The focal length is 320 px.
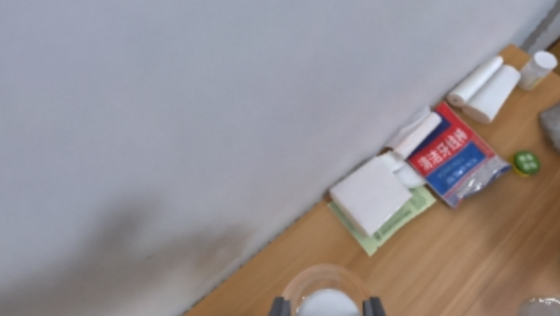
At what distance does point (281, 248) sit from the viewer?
19.83 inches

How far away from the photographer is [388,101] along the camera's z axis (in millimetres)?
368

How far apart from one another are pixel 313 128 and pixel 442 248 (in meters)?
0.320

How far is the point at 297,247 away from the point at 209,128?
1.143ft

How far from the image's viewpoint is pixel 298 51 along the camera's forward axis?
0.183 m

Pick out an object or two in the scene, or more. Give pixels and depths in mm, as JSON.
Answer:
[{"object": "white rolls", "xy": [489, 90], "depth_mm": 508}, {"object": "white tissue pack", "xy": [380, 191], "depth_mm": 473}]

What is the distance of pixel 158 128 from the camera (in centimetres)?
16.7

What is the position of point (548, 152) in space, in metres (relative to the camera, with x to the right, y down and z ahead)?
(0.458, -0.008, 0.489)

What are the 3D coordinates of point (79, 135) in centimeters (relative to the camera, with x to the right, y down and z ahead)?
(-7.8, -1.1, 14.3)

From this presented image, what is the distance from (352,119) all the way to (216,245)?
7.72 inches

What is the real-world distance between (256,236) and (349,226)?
0.144m

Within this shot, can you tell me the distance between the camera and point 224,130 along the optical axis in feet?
0.667

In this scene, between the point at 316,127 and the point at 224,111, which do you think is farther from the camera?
the point at 316,127

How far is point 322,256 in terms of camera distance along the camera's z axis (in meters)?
0.491

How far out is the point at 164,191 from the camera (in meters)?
0.219

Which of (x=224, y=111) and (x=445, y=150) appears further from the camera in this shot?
(x=445, y=150)

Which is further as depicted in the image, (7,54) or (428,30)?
(428,30)

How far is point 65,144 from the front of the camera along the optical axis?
14.3 centimetres
